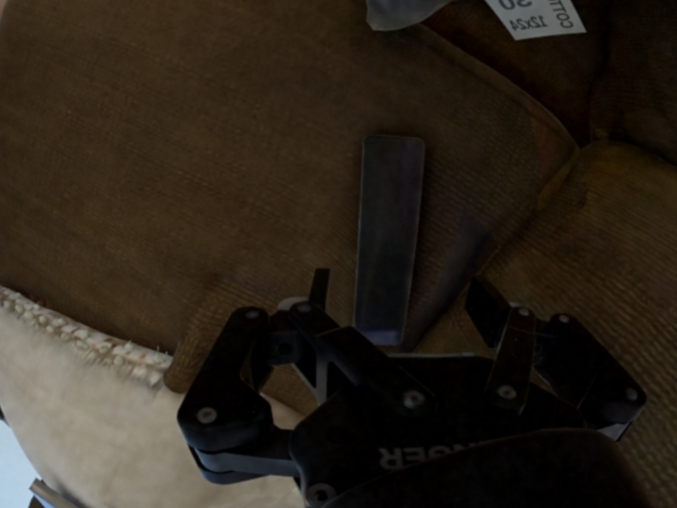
Input: I want the one farther from the camera, point (675,159) or point (523,393).
Output: I'd go with point (675,159).
Input: Distance from camera to the black remote control seen at (383,178): does it exceed 15cm?
Output: Yes
Input: Which is the more faraway one, point (379,328) or point (575,21)?
Output: Farther: point (379,328)
Input: the depth at point (26,159)?
Output: 19.1cm from the camera.
Input: How far does point (383,277) lie from the point of view of this shot?
Output: 21.3cm from the camera.
Input: What is the depth value of point (317,459)?
Output: Close to 6.0cm.
Input: What distance is there between point (523,393) and point (675,159)?
Output: approx 24.1cm
